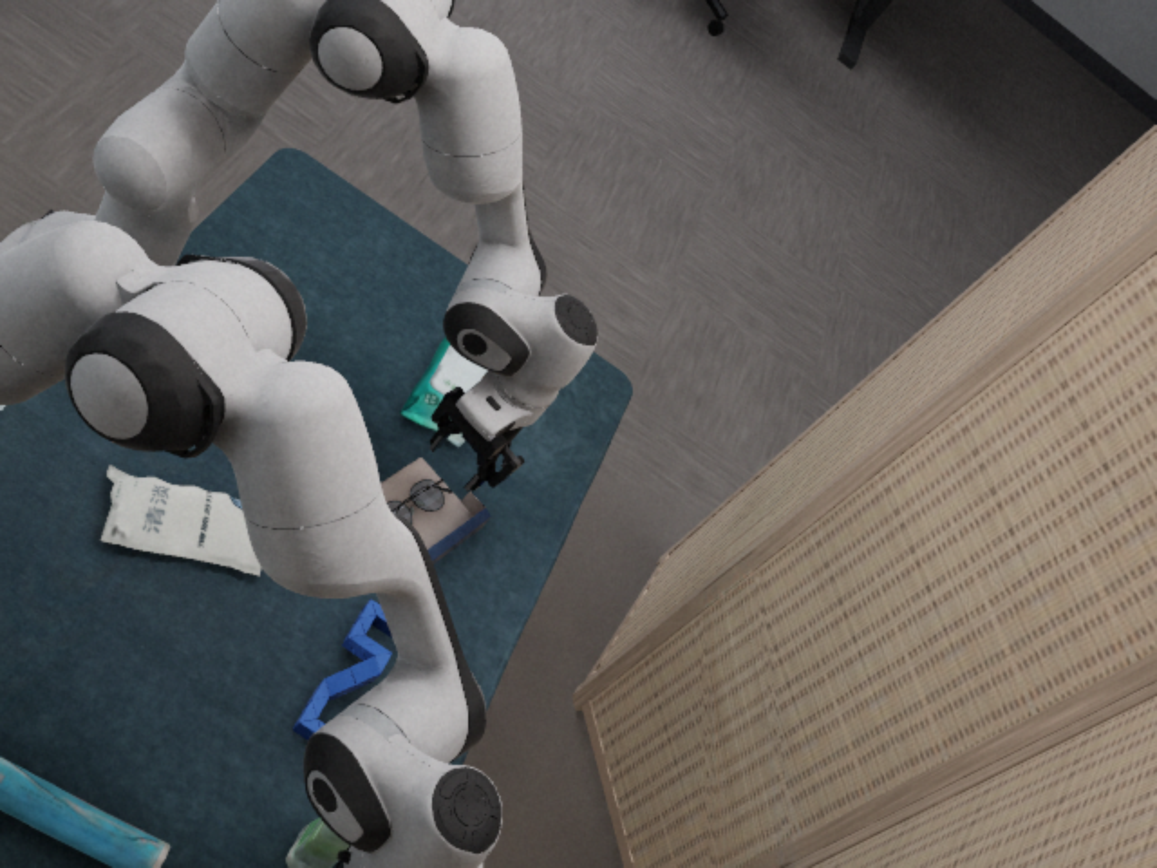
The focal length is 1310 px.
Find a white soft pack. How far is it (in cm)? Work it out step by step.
Position in the image: (134, 500)
Endpoints: (175, 554), (191, 486)
Size in pixels = √((191 − 175)² + (554 − 486)²) = 70 px
Physical size ≈ 8.8 cm
Distance = focal length × physical size / size in pixels = 1310 × 8.8 / 70 = 164.7 cm
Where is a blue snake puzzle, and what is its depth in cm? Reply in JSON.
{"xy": [369, 664], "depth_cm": 158.3}
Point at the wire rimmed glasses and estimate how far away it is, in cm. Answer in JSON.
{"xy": [432, 500], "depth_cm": 185.8}
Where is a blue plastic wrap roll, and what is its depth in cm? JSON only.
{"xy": [18, 791], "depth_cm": 131.8}
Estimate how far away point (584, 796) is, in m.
2.623
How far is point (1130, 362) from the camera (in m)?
1.725
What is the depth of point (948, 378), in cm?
205.2
